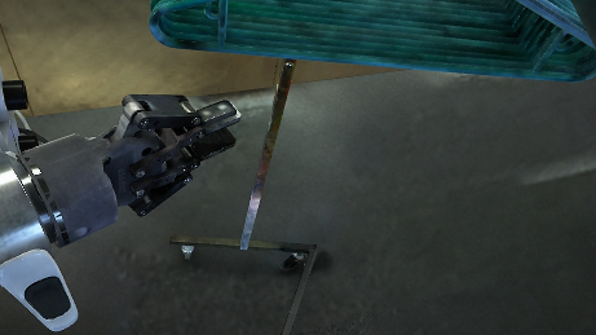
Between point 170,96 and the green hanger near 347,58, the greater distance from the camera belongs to the green hanger near 347,58.
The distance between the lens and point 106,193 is 34.8 centimetres.
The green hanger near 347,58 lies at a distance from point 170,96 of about 17.1 centimetres.
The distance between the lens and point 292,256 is 179.9 centimetres.
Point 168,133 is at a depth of 39.4 centimetres.
